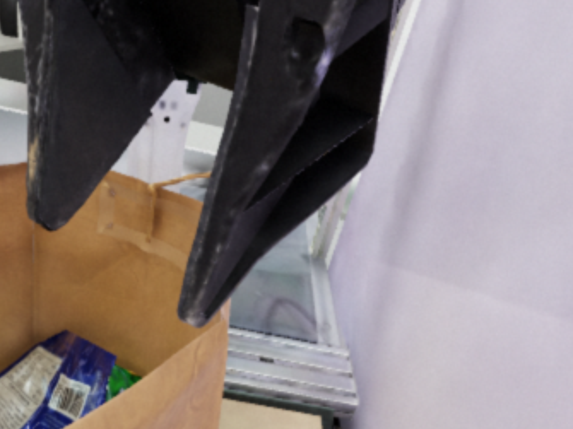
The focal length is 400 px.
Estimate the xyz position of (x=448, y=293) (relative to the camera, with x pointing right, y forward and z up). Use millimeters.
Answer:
(142, 374, -67)

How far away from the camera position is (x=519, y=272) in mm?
292

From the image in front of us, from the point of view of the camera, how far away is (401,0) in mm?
88

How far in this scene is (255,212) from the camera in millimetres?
117

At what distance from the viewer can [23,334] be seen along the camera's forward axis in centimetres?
33.8

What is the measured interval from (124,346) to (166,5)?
0.972ft

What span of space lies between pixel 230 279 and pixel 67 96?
75mm

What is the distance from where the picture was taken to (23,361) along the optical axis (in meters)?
0.33

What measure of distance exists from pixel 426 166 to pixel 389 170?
4.68 inches

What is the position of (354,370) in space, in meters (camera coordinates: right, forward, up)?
(0.089, 0.567, -0.206)

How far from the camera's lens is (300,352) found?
582 millimetres

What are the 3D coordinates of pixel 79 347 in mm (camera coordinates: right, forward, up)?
(-155, 299, -98)

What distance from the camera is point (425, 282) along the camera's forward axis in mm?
420

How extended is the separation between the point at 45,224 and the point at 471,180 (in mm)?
344

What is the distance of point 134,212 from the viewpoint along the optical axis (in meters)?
0.29

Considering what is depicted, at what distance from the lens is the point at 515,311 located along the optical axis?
0.29 metres
